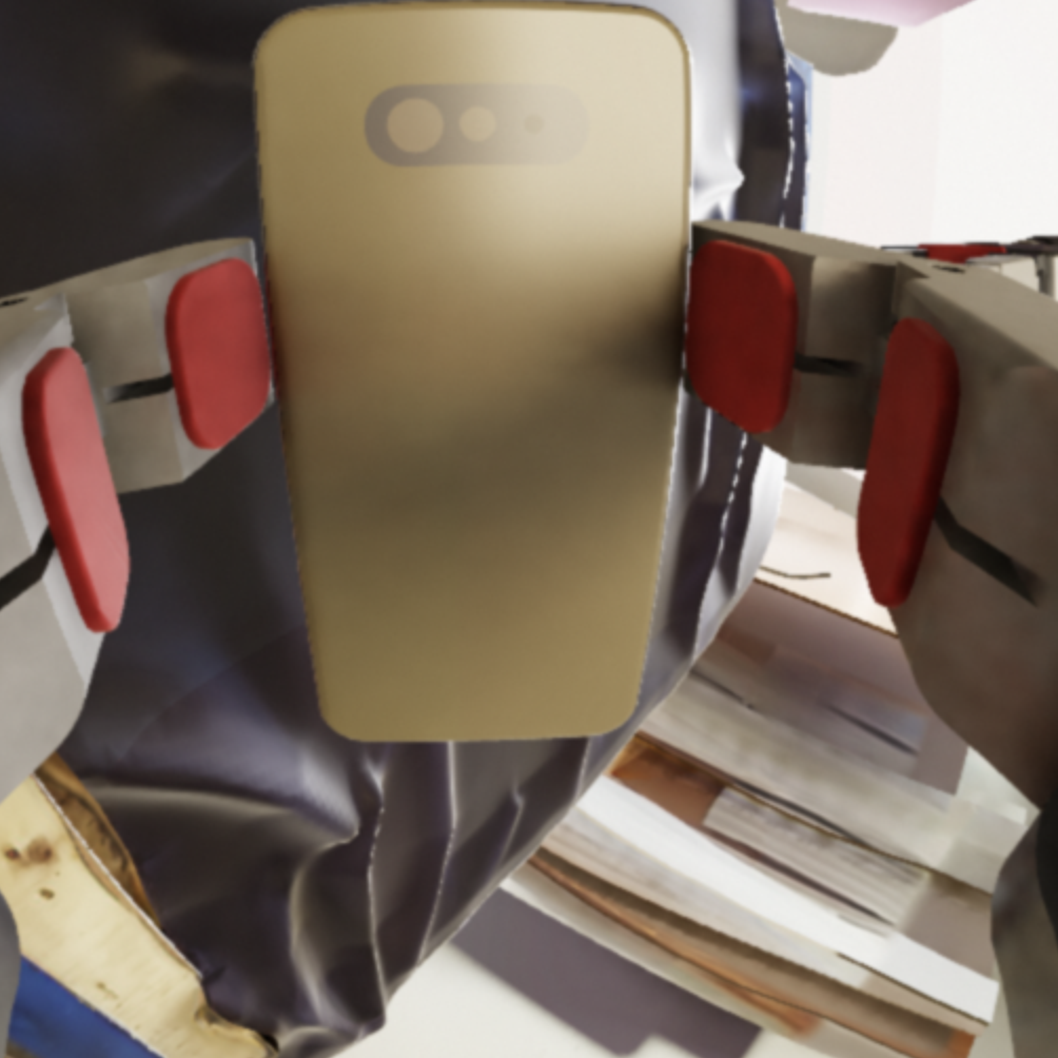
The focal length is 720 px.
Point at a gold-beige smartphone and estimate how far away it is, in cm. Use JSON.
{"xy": [555, 184], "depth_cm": 12.1}
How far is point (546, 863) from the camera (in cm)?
156.3
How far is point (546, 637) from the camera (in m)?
0.161
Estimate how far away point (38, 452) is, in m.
0.061
